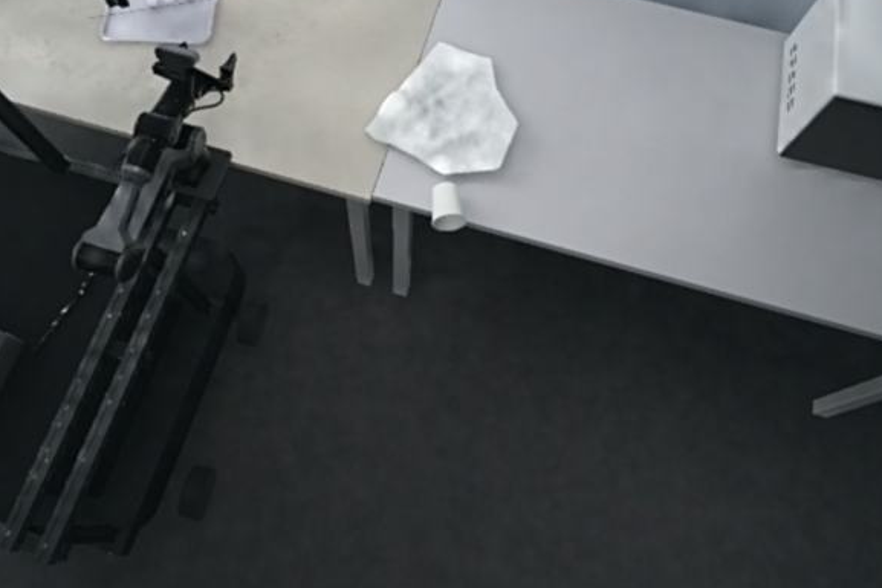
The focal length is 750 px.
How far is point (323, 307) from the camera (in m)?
2.250
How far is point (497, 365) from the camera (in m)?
2.185
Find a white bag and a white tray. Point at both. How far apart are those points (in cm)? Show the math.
White bag: at (477, 119), depth ≈ 162.6 cm
White tray: at (194, 25), depth ≈ 177.2 cm
Difference across the image ≈ 70.1 cm
Depth difference = 177.2 - 162.6 = 14.6 cm
Total distance = √(difference across the image² + depth difference²) = √(70.1² + 14.6²) = 71.6 cm
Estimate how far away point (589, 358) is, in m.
2.199
